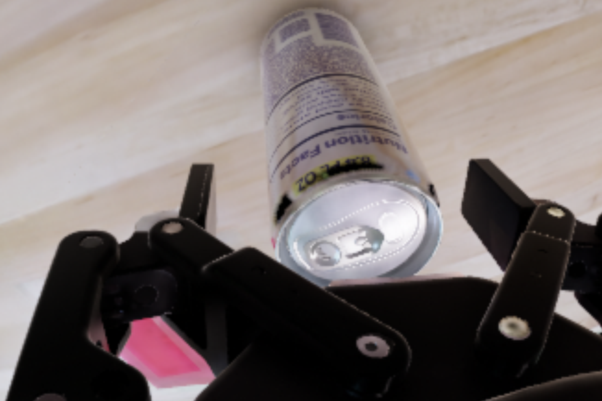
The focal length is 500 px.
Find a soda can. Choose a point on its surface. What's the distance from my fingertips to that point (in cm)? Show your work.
Where the fingertips would meet: pixel (339, 171), depth ≈ 17.2 cm
Soda can: pixel (364, 218), depth ≈ 13.9 cm
Ahead = object depth − fingertip depth = 13.9 − 17.2 = -3.3 cm
Right of the fingertips ≈ 0.1 cm
Down from the fingertips ≈ 1.2 cm
Distance = √(ahead² + right² + down²) = √((-3.3)² + 0.1² + 1.2²) = 3.5 cm
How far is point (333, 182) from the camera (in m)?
0.131
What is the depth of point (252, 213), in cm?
31.5
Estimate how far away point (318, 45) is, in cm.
19.7
